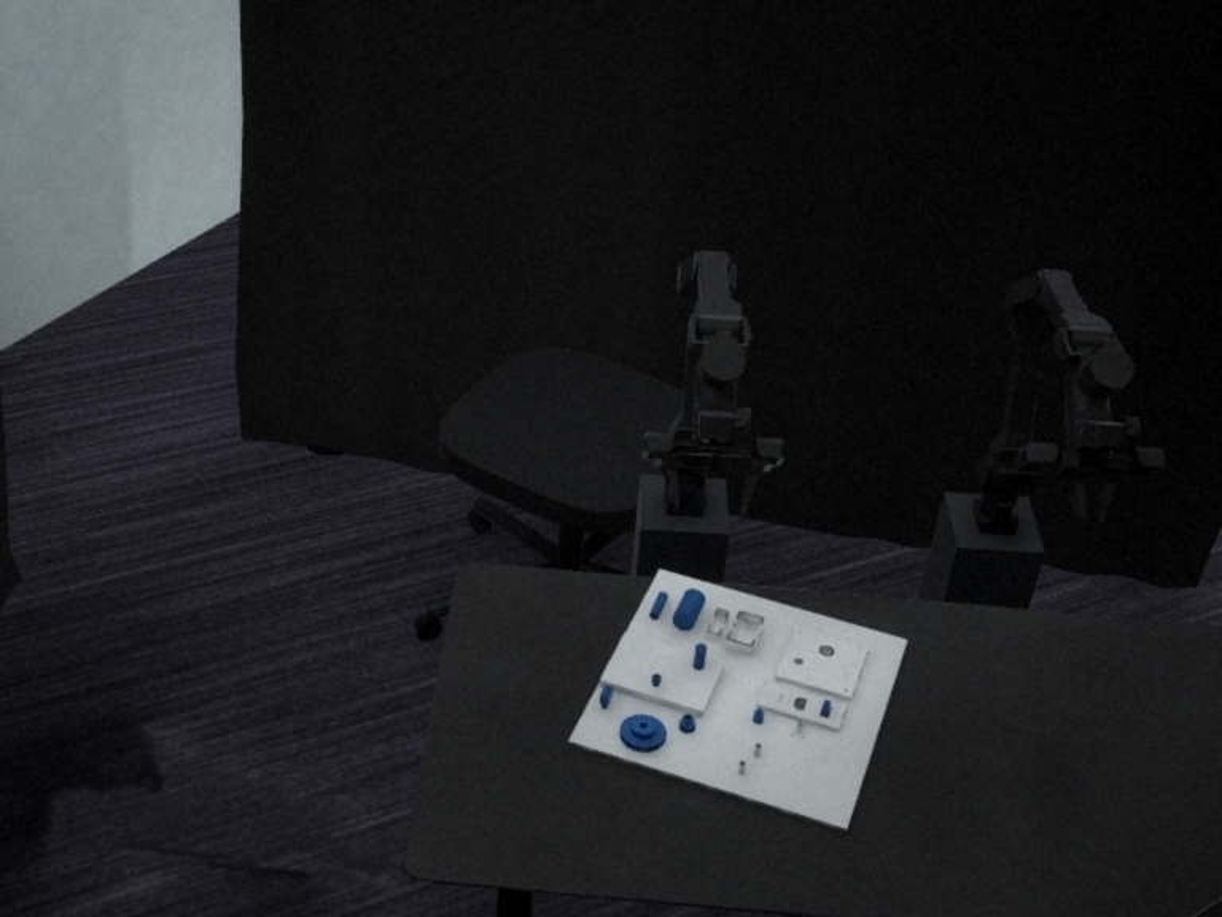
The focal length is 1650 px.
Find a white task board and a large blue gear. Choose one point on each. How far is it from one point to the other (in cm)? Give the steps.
White task board: at (740, 663), depth ≈ 234.9 cm
Large blue gear: at (630, 733), depth ≈ 221.4 cm
Offset across the image ≈ 17.6 cm
Depth offset = 234.9 - 221.4 = 13.5 cm
Straight-line distance = √(offset across the image² + depth offset²) = √(17.6² + 13.5²) = 22.2 cm
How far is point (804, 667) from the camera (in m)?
2.337
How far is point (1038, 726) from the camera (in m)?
2.298
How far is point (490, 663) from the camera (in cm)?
232.7
